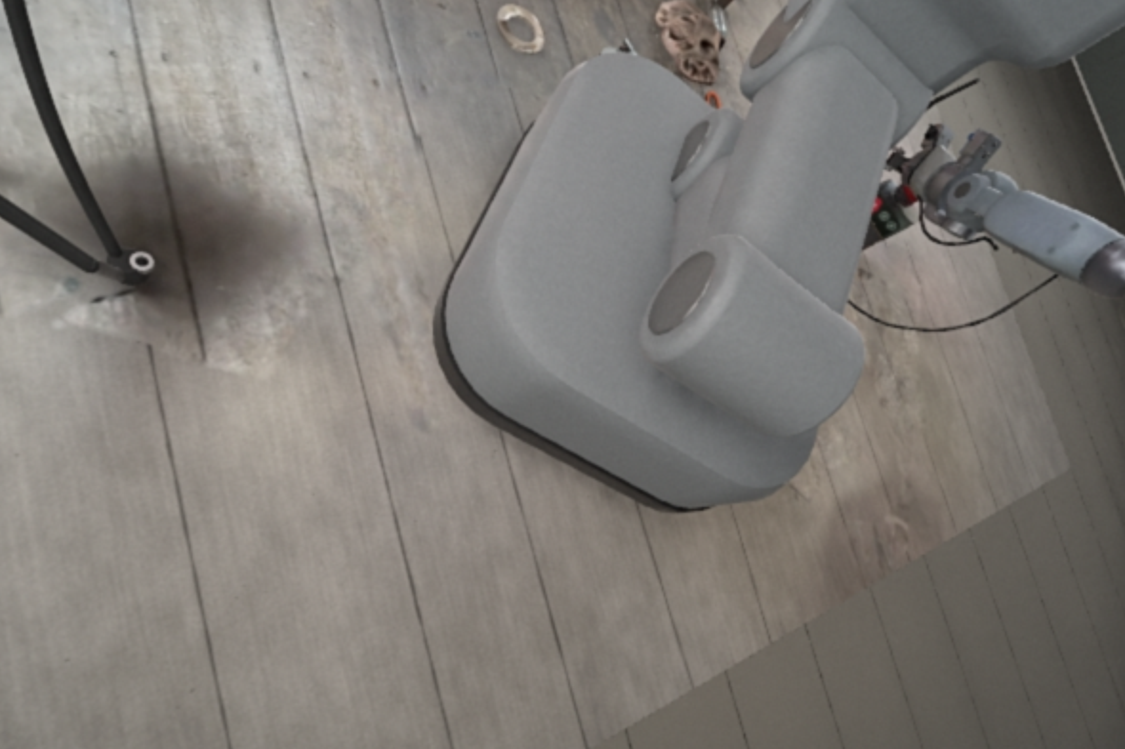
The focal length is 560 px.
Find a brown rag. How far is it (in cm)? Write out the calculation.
Pixel: (702, 44)
Endpoints: (674, 0), (714, 81)
Apparent size = √((714 − 674)² + (81 − 0)²) = 90 px
True size ≈ 20.5 cm
Depth = focal length × true size ÷ apparent size = 560 × 20.5 ÷ 90 = 127.6 cm
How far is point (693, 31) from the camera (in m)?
1.254
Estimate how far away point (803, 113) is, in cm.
61.1
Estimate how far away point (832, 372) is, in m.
0.557
